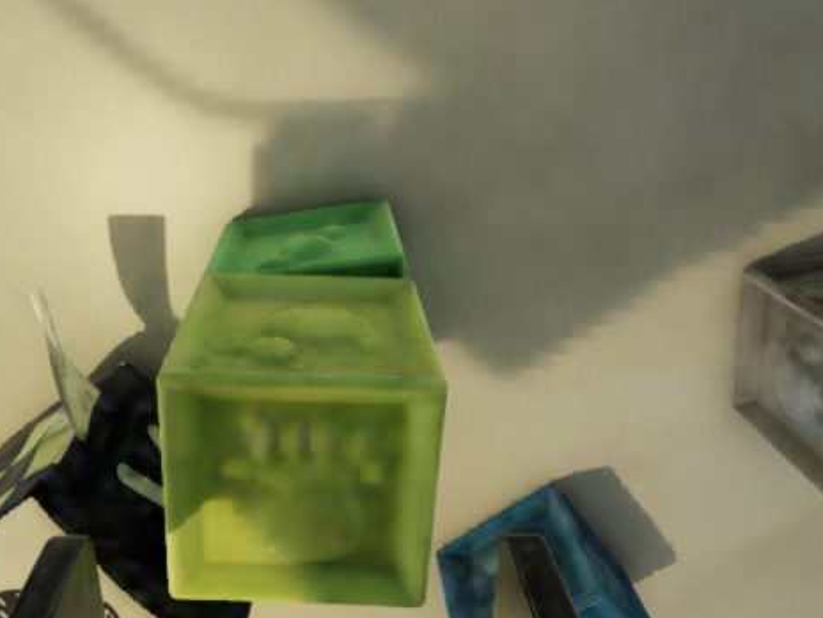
the yellow-green building block @ (313, 446) width ... 5.3 cm.
proximity winner the yellow-green building block @ (313, 446) vs the green building block @ (330, 229) ... The yellow-green building block.
real distance the green building block @ (330, 229) to the yellow-green building block @ (313, 446) ... 8.9 cm.
